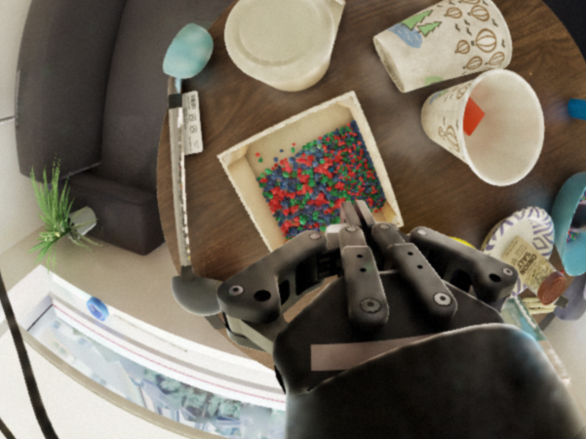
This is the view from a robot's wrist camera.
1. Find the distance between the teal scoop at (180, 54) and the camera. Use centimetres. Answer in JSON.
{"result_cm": 19.3}
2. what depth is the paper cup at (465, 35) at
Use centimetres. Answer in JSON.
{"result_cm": 14.3}
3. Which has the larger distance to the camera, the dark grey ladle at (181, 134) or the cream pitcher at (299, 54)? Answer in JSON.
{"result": "dark grey ladle"}
